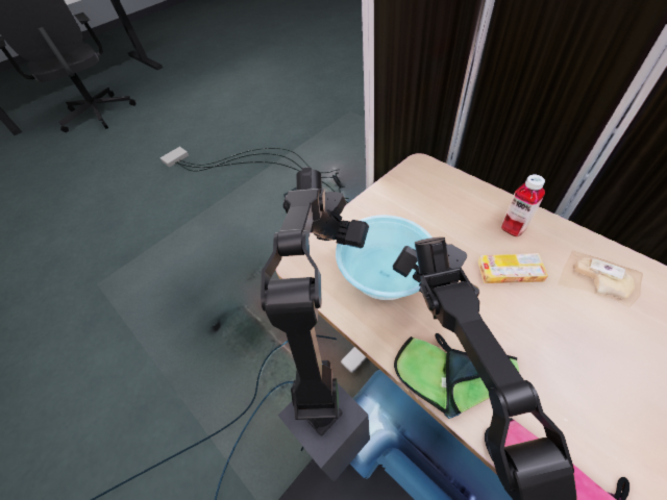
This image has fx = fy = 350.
depth of the yellow box at pixel (507, 268) - 0.900 m
the yellow box at pixel (507, 268) → the spot at (495, 219) length - 0.203 m
the green cloth at pixel (466, 389) camera range - 0.730 m
the red juice bottle at pixel (513, 225) distance from viewpoint - 0.969 m
the spot at (374, 41) z-depth - 1.003 m
depth reading for the spot at (381, 194) - 1.156 m
